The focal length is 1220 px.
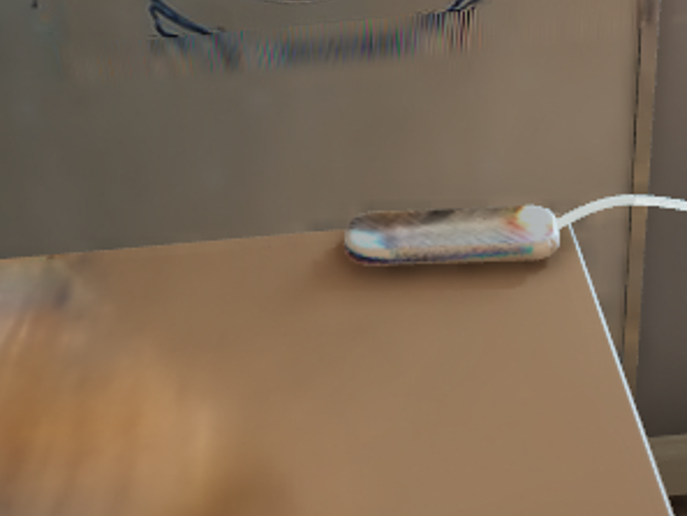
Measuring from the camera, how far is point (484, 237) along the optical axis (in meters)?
0.39

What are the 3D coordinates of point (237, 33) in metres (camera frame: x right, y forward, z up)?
(-0.094, 1.088, 0.199)

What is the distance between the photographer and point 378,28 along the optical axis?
1091mm

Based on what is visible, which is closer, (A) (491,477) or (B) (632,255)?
(A) (491,477)

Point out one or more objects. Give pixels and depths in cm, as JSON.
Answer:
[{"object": "white adapter", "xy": [521, 234], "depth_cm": 39.1}]

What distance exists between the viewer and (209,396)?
1.148ft

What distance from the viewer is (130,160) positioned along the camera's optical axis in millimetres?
1151

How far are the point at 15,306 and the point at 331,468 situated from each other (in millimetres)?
131

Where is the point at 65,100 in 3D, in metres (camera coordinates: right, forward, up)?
(-0.252, 1.116, 0.143)

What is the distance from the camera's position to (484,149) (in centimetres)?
116.0

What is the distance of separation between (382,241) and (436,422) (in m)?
0.08

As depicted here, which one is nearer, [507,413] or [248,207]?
[507,413]

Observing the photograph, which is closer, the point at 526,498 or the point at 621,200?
the point at 526,498

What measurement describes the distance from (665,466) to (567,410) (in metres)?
1.18

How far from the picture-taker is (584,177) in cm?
118.1

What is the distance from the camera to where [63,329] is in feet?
1.25

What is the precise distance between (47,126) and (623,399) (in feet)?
2.89

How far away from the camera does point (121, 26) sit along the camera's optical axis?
1.08 m
